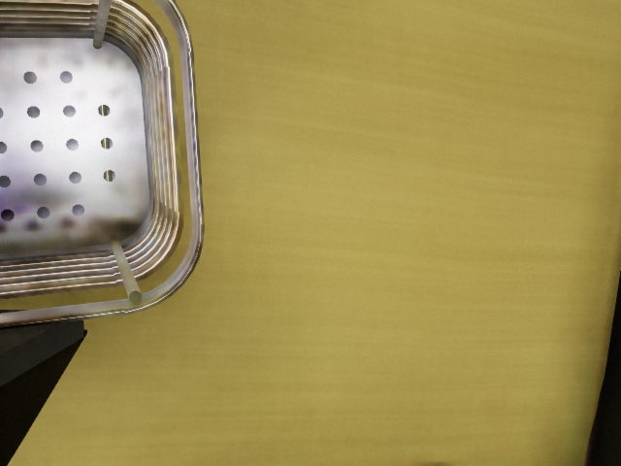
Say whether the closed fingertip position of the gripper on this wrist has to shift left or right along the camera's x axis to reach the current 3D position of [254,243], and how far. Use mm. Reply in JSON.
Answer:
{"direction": "right", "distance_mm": 41}

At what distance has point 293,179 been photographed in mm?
299

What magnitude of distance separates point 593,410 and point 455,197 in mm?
152

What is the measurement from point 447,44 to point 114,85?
0.536 ft

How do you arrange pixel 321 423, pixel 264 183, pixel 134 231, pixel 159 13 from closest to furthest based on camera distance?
pixel 134 231, pixel 159 13, pixel 264 183, pixel 321 423

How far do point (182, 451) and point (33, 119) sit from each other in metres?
0.160

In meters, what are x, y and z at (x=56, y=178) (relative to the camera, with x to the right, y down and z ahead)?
(-0.086, -0.019, 0.226)

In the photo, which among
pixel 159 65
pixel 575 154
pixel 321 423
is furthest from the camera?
pixel 575 154

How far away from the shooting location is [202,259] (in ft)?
0.953

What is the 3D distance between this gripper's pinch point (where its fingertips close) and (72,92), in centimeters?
7.0

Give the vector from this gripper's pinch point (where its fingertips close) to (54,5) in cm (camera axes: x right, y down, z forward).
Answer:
(0.0, -3.8, 1.1)

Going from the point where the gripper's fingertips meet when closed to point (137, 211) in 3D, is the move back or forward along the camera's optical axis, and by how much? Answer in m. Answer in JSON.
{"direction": "forward", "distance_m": 0.075}

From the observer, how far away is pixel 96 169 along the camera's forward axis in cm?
23.0

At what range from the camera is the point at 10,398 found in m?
0.128

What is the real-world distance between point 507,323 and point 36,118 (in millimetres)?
246

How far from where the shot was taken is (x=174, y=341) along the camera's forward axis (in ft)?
0.954

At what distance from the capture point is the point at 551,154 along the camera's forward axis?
0.342 m

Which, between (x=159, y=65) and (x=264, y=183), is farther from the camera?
(x=264, y=183)

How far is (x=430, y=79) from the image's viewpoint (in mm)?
315

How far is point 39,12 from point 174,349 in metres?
0.157

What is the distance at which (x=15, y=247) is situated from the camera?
0.224 metres

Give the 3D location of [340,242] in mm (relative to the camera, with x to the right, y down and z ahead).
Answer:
(14, 4, 310)

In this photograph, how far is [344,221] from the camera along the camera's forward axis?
12.20 inches

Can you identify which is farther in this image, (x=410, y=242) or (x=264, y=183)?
(x=410, y=242)

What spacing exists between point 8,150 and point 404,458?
0.770 feet

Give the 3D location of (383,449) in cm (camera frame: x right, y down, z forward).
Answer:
(3.7, 10.8, 33.1)

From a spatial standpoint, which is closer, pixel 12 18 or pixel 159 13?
pixel 12 18
